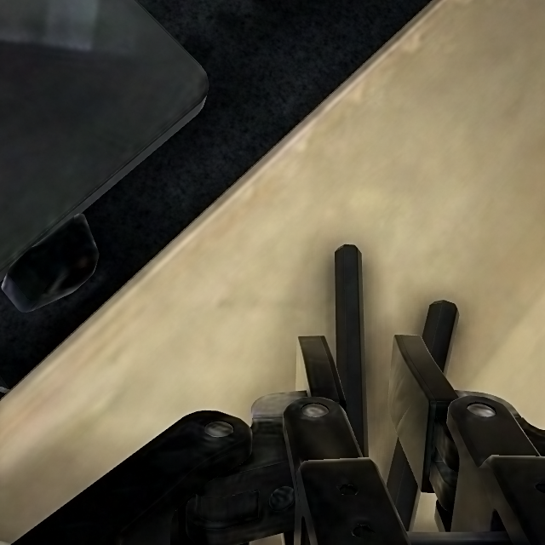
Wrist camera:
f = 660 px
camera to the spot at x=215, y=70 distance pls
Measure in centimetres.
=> Approx. 119.9 centimetres
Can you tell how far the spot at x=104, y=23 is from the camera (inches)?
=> Approx. 13.9 inches
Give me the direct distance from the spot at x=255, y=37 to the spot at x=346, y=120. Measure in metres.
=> Approx. 1.067 metres
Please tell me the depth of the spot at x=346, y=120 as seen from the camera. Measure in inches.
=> Approx. 9.5 inches
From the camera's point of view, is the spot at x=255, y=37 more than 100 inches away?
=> Nope
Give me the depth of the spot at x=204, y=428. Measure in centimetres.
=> Approx. 11.6 centimetres
